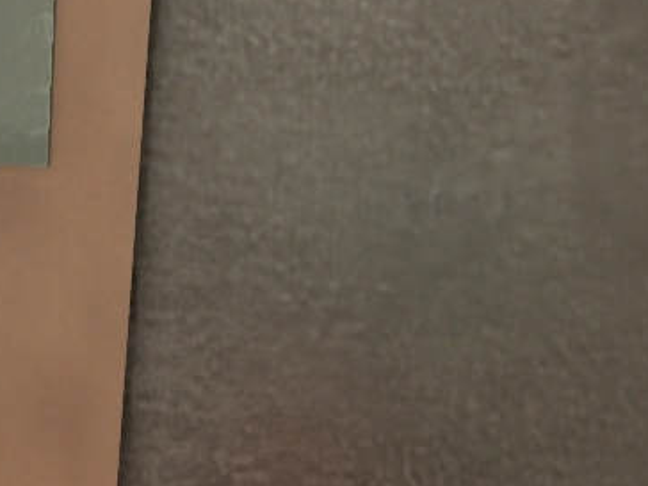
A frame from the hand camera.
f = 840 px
Operator: Distance of the point at (x=95, y=312) from camera < 4 in?
A) No
B) Yes
Robot: A)
Operator: the camera and the point at (x=134, y=82) more than 4 in apart?
A) No
B) Yes
Robot: B)
Operator: The point at (x=95, y=312) from the point at (x=52, y=337), distance?
A) 0.5 in
B) 1.0 in
Robot: A)
Operator: Measure how far the point at (x=59, y=453) and the point at (x=134, y=82) are from each other.
A) 1.9 in
B) 3.8 in
Robot: B)
